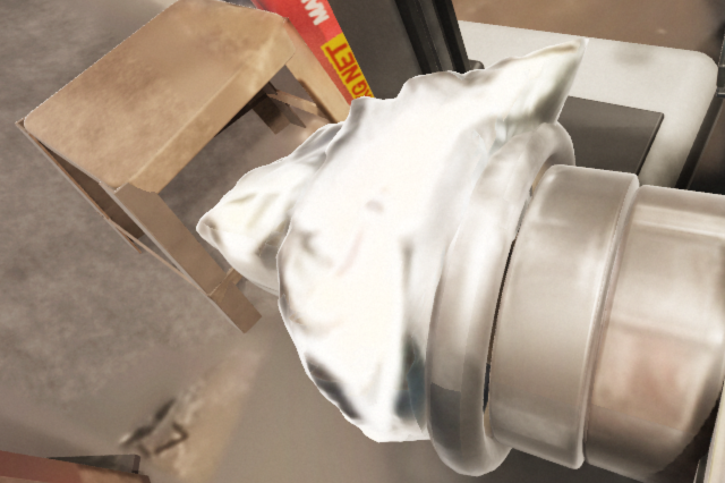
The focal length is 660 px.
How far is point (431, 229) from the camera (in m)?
0.219
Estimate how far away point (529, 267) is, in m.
0.216
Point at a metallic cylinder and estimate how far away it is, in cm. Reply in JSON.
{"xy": [595, 263], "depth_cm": 20.8}
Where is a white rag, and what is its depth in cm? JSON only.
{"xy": [358, 280], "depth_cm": 22.0}
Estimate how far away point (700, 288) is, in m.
0.196
